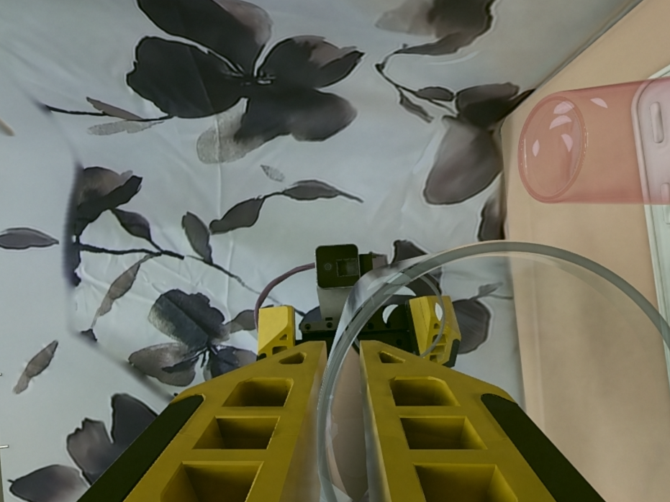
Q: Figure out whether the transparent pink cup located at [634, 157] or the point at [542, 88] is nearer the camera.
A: the transparent pink cup located at [634, 157]
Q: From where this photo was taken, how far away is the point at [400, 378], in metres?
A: 0.071 m
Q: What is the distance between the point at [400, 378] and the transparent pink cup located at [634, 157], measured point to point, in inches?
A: 7.6 in
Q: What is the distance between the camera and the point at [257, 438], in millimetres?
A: 62 mm
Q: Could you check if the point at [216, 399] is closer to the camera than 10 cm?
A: yes
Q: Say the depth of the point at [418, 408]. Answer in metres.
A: 0.060 m
